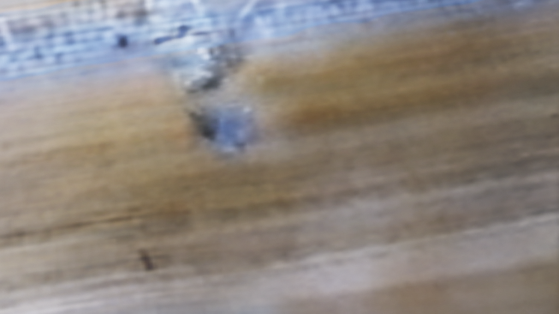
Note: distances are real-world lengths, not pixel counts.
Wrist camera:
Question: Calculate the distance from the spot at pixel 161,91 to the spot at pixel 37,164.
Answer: About 41 millimeters, straight-line.

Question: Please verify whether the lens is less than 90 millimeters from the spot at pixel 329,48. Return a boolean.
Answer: False

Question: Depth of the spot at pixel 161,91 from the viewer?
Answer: Close to 116 millimeters.

